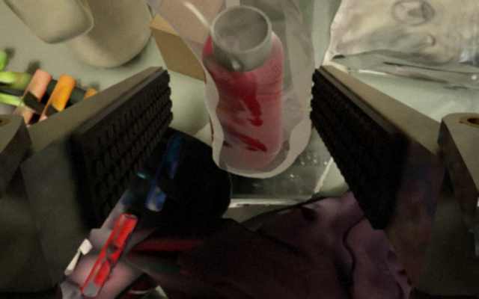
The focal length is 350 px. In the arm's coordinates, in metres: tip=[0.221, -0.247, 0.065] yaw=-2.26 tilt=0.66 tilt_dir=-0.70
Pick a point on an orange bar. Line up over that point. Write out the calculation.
Orange bar: at (58, 102)
Going straight down, the gripper lands at: (241, 105)
Offset right in the image ~ -0.128 m
Offset up in the image ~ 0.040 m
Image right, in the arm's axes = (cos(yaw), sin(yaw)) = (cos(-2.26), sin(-2.26)) = (-0.636, -0.772)
Image up, in the arm's axes = (-sin(yaw), cos(yaw)) = (0.772, -0.636)
Move = offset right * image right + offset up * image up = -0.128 * (-0.636, -0.772) + 0.040 * (0.772, -0.636) = (0.112, 0.073) m
Target = tip + move = (0.221, -0.247) + (0.112, 0.073) = (0.333, -0.174) m
Distance to move = sqrt(0.112**2 + 0.073**2) = 0.134 m
Lined up before the move (within 0.02 m)? 0.134 >= 0.02, so no
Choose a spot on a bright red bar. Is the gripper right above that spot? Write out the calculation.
Bright red bar: at (119, 232)
Going straight down, the gripper lands at: (241, 105)
Offset right in the image ~ -0.082 m
Offset up in the image ~ -0.047 m
Image right, in the arm's axes = (cos(yaw), sin(yaw)) = (cos(-2.26), sin(-2.26)) = (-0.636, -0.772)
Image up, in the arm's axes = (-sin(yaw), cos(yaw)) = (0.772, -0.636)
Move = offset right * image right + offset up * image up = -0.082 * (-0.636, -0.772) + (-0.047) * (0.772, -0.636) = (0.016, 0.093) m
Target = tip + move = (0.221, -0.247) + (0.016, 0.093) = (0.237, -0.154) m
Distance to move = sqrt(0.016**2 + 0.093**2) = 0.094 m
Lined up (within 0.02 m)? 0.094 >= 0.02, so no
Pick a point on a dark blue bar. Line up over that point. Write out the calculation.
Dark blue bar: at (172, 151)
Going straight down, the gripper lands at: (241, 105)
Offset right in the image ~ -0.045 m
Offset up in the image ~ 0.003 m
Image right, in the arm's axes = (cos(yaw), sin(yaw)) = (cos(-2.26), sin(-2.26)) = (-0.636, -0.772)
Image up, in the arm's axes = (-sin(yaw), cos(yaw)) = (0.772, -0.636)
Move = offset right * image right + offset up * image up = -0.045 * (-0.636, -0.772) + 0.003 * (0.772, -0.636) = (0.031, 0.033) m
Target = tip + move = (0.221, -0.247) + (0.031, 0.033) = (0.252, -0.214) m
Distance to move = sqrt(0.031**2 + 0.033**2) = 0.045 m
Lined up before the move (within 0.02 m)? 0.045 >= 0.02, so no
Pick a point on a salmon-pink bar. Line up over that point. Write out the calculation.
Salmon-pink bar: at (34, 90)
Going straight down, the gripper lands at: (241, 105)
Offset right in the image ~ -0.147 m
Offset up in the image ~ 0.049 m
Image right, in the arm's axes = (cos(yaw), sin(yaw)) = (cos(-2.26), sin(-2.26)) = (-0.636, -0.772)
Image up, in the arm's axes = (-sin(yaw), cos(yaw)) = (0.772, -0.636)
Move = offset right * image right + offset up * image up = -0.147 * (-0.636, -0.772) + 0.049 * (0.772, -0.636) = (0.131, 0.082) m
Target = tip + move = (0.221, -0.247) + (0.131, 0.082) = (0.352, -0.165) m
Distance to move = sqrt(0.131**2 + 0.082**2) = 0.155 m
Lined up before the move (within 0.02 m)? 0.155 >= 0.02, so no
